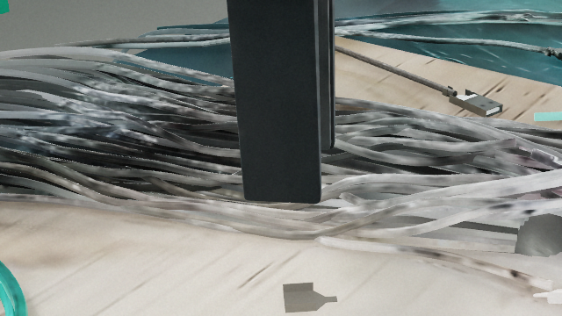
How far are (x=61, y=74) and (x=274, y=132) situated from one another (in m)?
0.225

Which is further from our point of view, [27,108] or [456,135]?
[27,108]

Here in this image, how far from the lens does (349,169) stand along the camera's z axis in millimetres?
374

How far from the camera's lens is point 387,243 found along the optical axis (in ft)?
1.156

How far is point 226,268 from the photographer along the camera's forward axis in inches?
13.47

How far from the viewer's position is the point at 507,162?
359 millimetres

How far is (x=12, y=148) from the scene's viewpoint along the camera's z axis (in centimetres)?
42.1

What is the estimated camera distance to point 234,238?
0.361m

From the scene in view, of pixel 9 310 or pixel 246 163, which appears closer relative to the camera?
pixel 246 163

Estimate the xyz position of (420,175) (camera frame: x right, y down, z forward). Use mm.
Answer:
(56, 7, 358)

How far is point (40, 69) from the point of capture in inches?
17.33

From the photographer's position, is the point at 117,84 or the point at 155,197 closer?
the point at 155,197

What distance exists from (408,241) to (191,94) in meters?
0.150

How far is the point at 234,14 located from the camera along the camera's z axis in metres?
0.223

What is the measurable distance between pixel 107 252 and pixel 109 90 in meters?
0.099

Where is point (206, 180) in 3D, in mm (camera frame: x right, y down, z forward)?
(-32, 10, 388)

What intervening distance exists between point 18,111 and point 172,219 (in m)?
0.107
